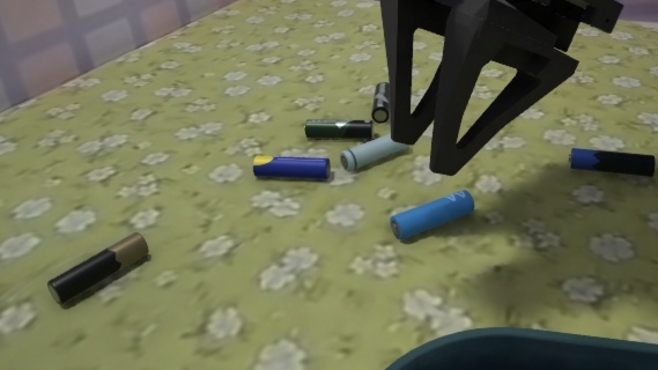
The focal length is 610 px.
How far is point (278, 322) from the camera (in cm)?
28.6
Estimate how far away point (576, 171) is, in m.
0.389
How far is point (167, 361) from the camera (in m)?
0.268
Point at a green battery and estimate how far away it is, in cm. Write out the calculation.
Position in the image: (342, 126)
Endpoints: (304, 128), (373, 128)
Size in the image = 373 - 304 = 69 px
Actual size ≈ 5.0 cm
Depth = focal length × actual size / size in the image = 610 × 5.0 / 69 = 44.2 cm
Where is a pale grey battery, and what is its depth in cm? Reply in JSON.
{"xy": [356, 161], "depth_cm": 39.9}
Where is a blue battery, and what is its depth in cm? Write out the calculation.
Position in the image: (271, 169)
Endpoints: (253, 166), (330, 168)
Size in the image = √((330 - 253)² + (168 - 166)²) = 77 px
Actual size ≈ 5.1 cm
Depth = focal length × actual size / size in the image = 610 × 5.1 / 77 = 40.4 cm
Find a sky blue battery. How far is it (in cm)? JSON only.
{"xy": [444, 211], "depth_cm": 34.1}
